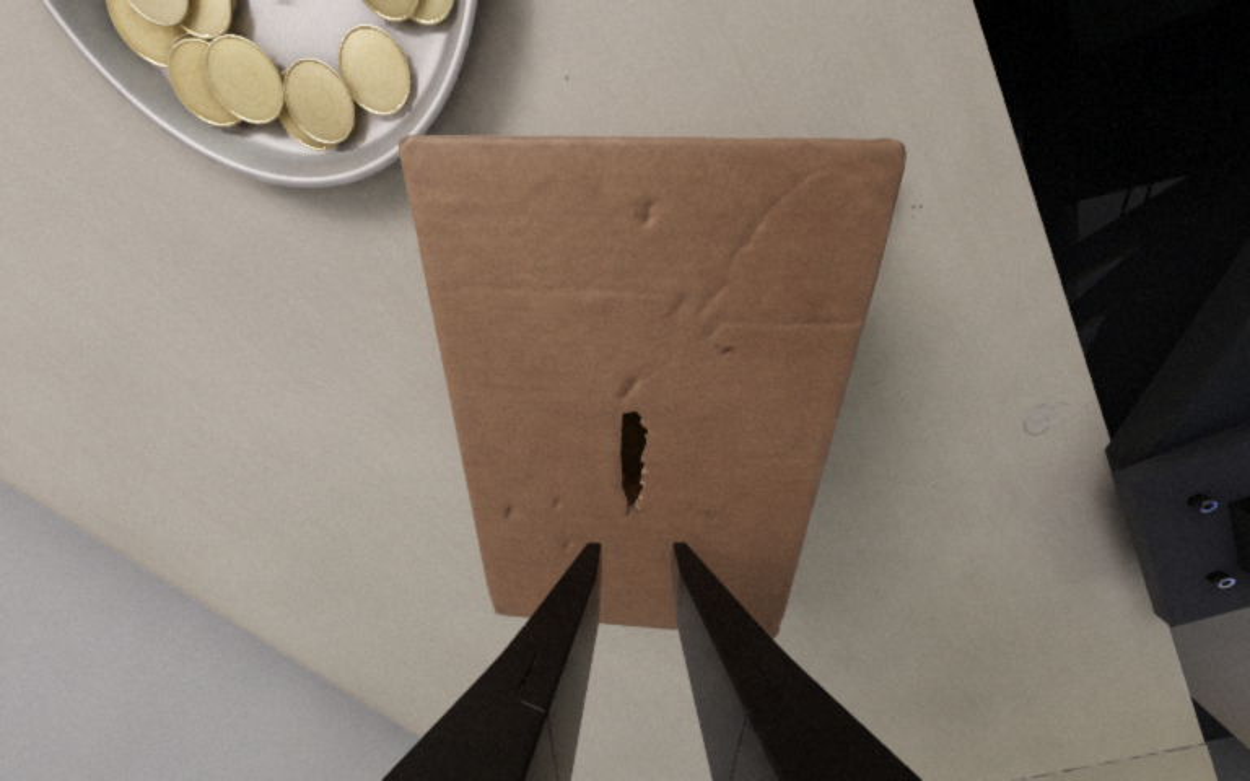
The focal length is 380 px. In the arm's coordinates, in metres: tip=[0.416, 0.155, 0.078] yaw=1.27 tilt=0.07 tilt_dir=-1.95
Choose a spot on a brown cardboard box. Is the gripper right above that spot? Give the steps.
Brown cardboard box: pixel (686, 370)
Going straight down, the gripper lands at: (645, 374)
Gap right in the image ≈ 0.014 m
Gap up in the image ≈ 0.044 m
Image right, in the arm's axes = (cos(yaw), sin(yaw)) = (cos(1.27), sin(1.27)) = (0.296, 0.955)
Image up, in the arm's axes = (-sin(yaw), cos(yaw)) = (-0.955, 0.296)
Move = gap right × image right + gap up × image up = 0.014 × (0.296, 0.955) + 0.044 × (-0.955, 0.296) = (-0.038, 0.026) m
Goal = tip + move = (0.416, 0.155) + (-0.038, 0.026) = (0.378, 0.181) m
Distance to move = √((-0.038)² + 0.026²) = 0.046 m
Lined up (within 0.02 m)? 0.046 ≥ 0.02, so no
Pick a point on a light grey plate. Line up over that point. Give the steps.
Light grey plate: pixel (282, 158)
Going straight down, the gripper lands at: (645, 374)
Gap right in the image ≈ -0.186 m
Gap up in the image ≈ 0.115 m
Image right, in the arm's axes = (cos(yaw), sin(yaw)) = (cos(1.27), sin(1.27)) = (0.296, 0.955)
Image up, in the arm's axes = (-sin(yaw), cos(yaw)) = (-0.955, 0.296)
Move = gap right × image right + gap up × image up = -0.186 × (0.296, 0.955) + 0.115 × (-0.955, 0.296) = (-0.165, -0.144) m
Goal = tip + move = (0.416, 0.155) + (-0.165, -0.144) = (0.251, 0.011) m
Distance to move = √((-0.165)² + (-0.144)²) = 0.219 m
Lined up before the move (within 0.02 m)? 0.219 ≥ 0.02, so no
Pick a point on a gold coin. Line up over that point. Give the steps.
Gold coin: pixel (259, 88)
Going straight down, the gripper lands at: (645, 374)
Gap right in the image ≈ -0.186 m
Gap up in the image ≈ 0.143 m
Image right, in the arm's axes = (cos(yaw), sin(yaw)) = (cos(1.27), sin(1.27)) = (0.296, 0.955)
Image up, in the arm's axes = (-sin(yaw), cos(yaw)) = (-0.955, 0.296)
Move = gap right × image right + gap up × image up = -0.186 × (0.296, 0.955) + 0.143 × (-0.955, 0.296) = (-0.192, -0.135) m
Goal = tip + move = (0.416, 0.155) + (-0.192, -0.135) = (0.224, 0.020) m
Distance to move = √((-0.192)² + (-0.135)²) = 0.235 m
Lined up before the move (within 0.02 m)? 0.235 ≥ 0.02, so no
